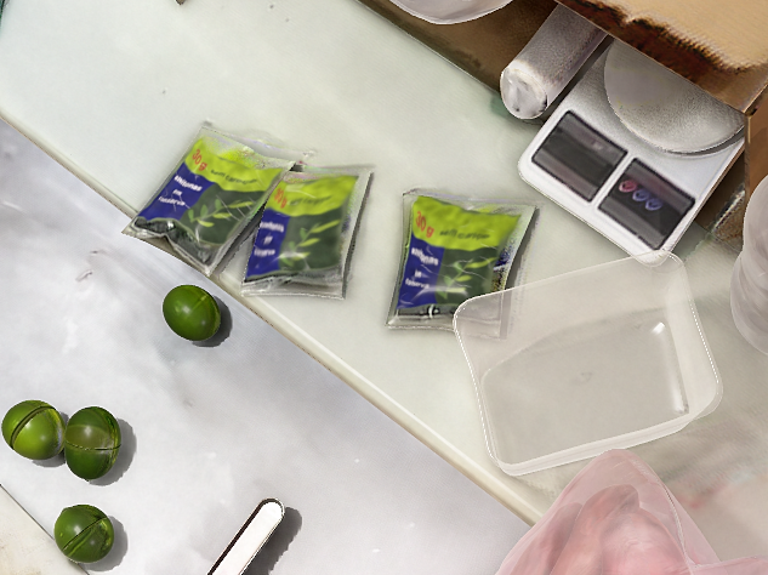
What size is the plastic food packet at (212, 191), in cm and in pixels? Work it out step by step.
Real span ≈ 11.9 cm
Edge pixels: (166, 252), (247, 146)
Apparent span = √((247 - 166)² + (252 - 146)²) = 133 px
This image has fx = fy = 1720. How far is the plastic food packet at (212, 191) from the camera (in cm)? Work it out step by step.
Depth = focal length · real span / apparent span = 1720 · 11.9 / 133 = 153.9 cm
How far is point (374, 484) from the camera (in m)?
1.528
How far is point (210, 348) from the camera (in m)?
1.595
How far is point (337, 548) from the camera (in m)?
1.513
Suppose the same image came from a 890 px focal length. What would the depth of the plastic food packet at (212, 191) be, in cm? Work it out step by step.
Depth = focal length · real span / apparent span = 890 · 11.9 / 133 = 79.6 cm
